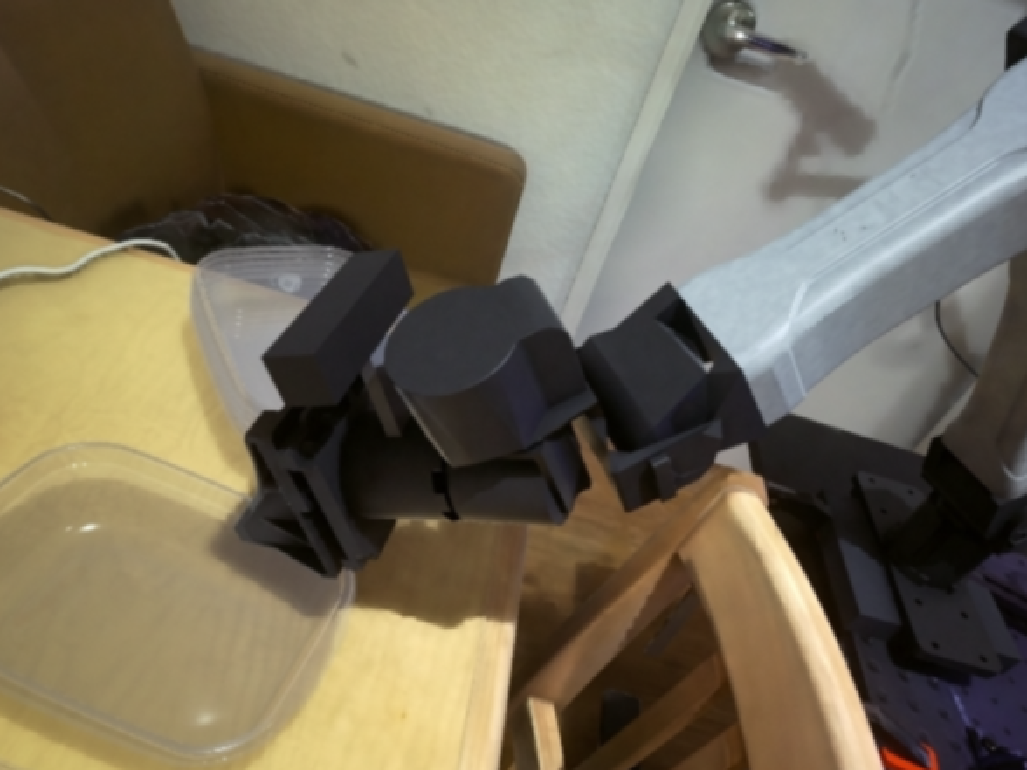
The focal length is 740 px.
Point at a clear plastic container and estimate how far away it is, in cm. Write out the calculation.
Pixel: (27, 629)
Edges: (67, 724), (185, 469)
Span in pixels = sqrt((185 - 67)**2 + (724 - 469)**2) = 281 px
Real span ~ 15.3 cm
Depth = focal length * real span / span in pixels = 740 * 15.3 / 281 = 40.3 cm
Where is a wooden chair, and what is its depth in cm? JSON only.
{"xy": [765, 627], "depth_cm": 42.9}
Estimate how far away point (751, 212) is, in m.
1.50
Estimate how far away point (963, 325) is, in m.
1.58
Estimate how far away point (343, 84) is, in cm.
131.7
